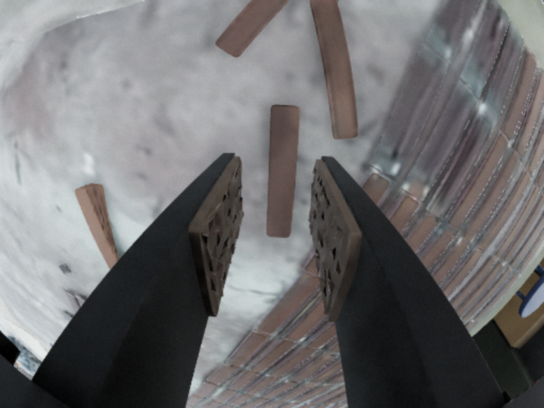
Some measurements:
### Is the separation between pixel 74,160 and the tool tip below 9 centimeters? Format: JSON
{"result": false}

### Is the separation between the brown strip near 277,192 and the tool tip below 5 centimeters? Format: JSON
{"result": true}

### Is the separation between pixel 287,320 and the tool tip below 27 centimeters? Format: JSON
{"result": true}

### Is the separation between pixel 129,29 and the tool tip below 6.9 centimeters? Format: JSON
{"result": false}

